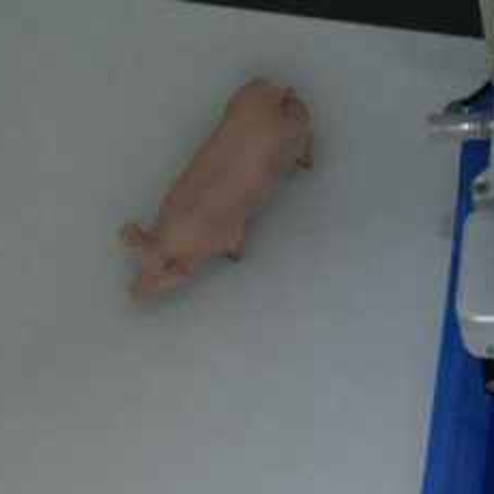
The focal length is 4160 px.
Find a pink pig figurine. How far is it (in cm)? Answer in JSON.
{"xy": [218, 179], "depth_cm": 153.2}
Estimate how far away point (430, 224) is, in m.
1.566
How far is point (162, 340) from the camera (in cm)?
157.4
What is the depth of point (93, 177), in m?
1.589
